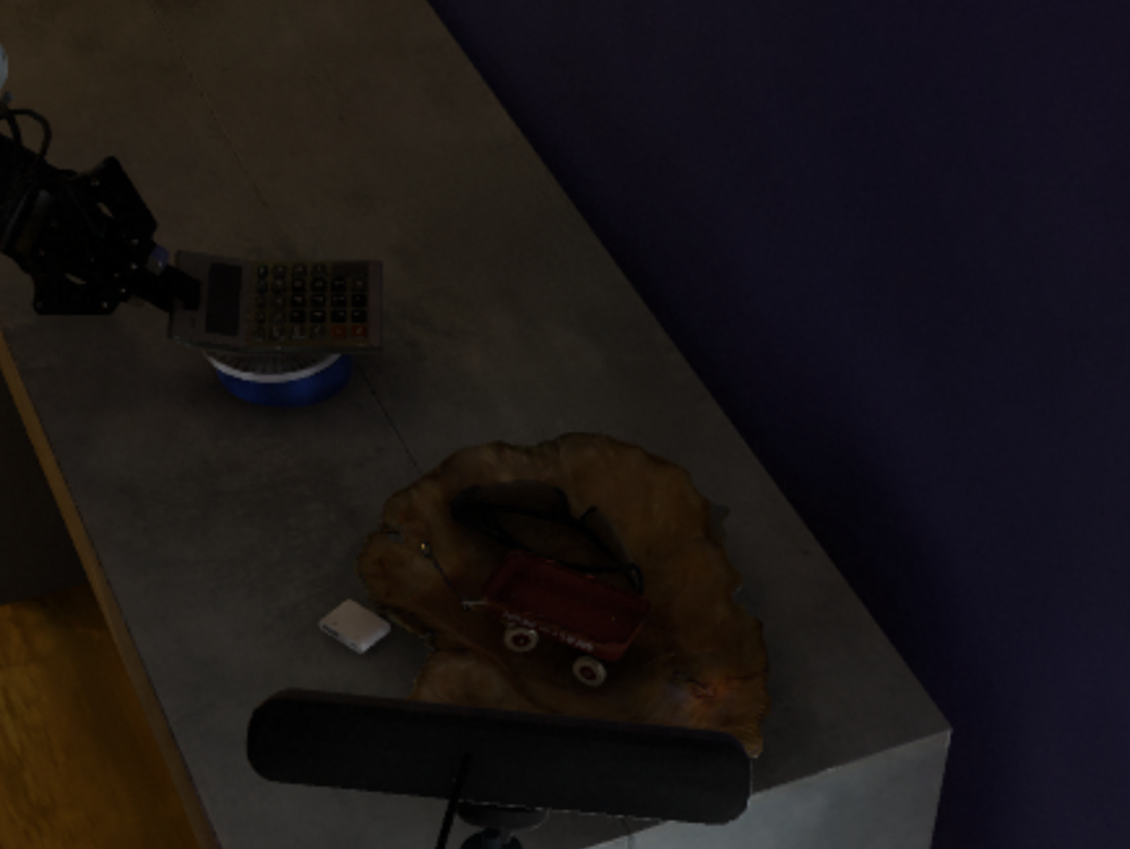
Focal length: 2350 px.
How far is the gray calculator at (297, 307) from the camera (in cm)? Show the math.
Physical size ≈ 14.5 cm
Edges: (169, 301), (382, 312)
Size in pixels = √((382 − 169)² + (312 − 301)²) = 213 px
Distance = focal length × physical size / size in pixels = 2350 × 14.5 / 213 = 160.0 cm
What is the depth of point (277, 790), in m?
1.40
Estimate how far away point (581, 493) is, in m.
1.56
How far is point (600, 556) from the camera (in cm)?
154.6
